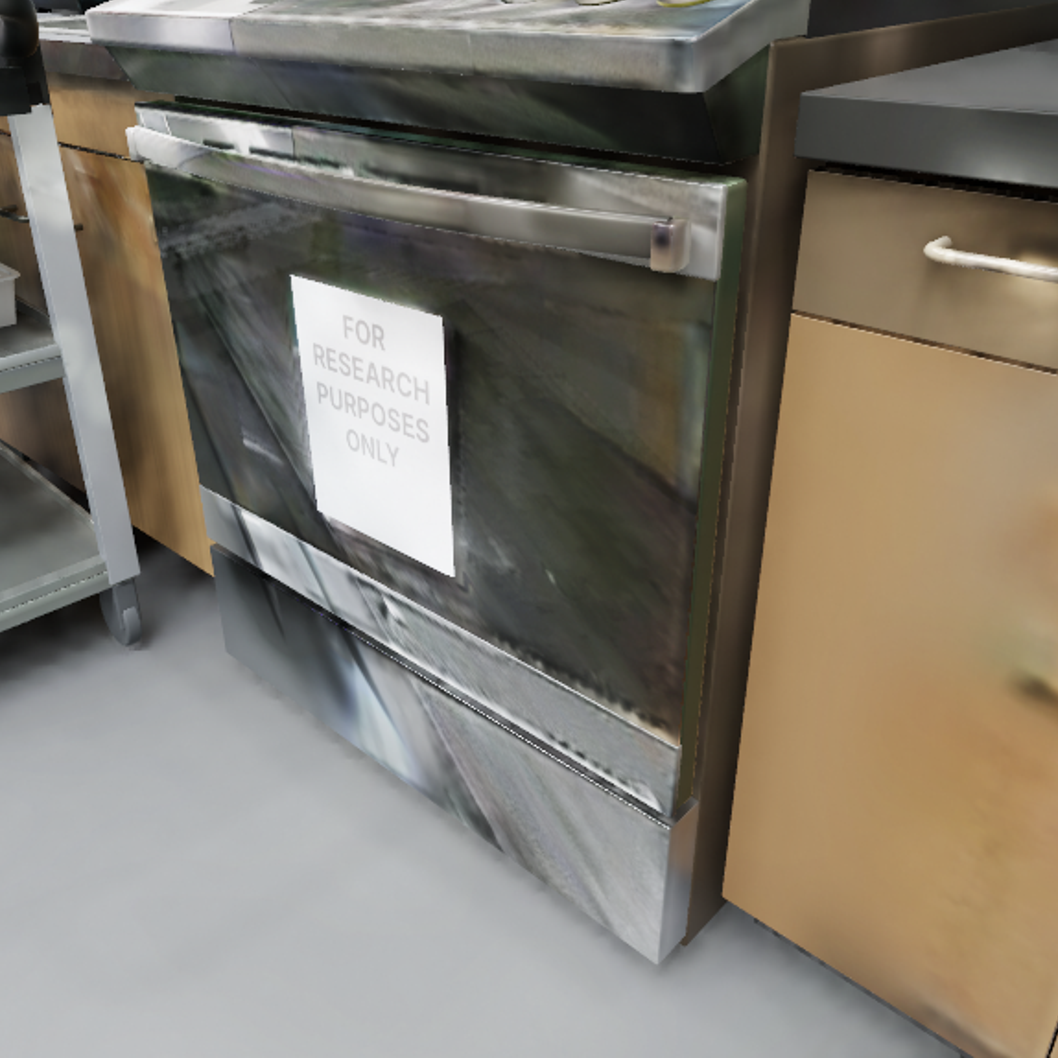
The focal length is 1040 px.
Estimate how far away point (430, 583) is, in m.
1.078
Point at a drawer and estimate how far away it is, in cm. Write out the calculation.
Pixel: (900, 227)
Endpoints: (924, 338), (945, 182)
Span in the image = √((945 - 924)² + (338 - 182)²) = 157 px
Actual span ≈ 10.2 cm
Depth = focal length × actual span / span in the image = 1040 × 10.2 / 157 = 67.6 cm
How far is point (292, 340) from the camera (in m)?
1.101
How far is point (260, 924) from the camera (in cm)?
113.4
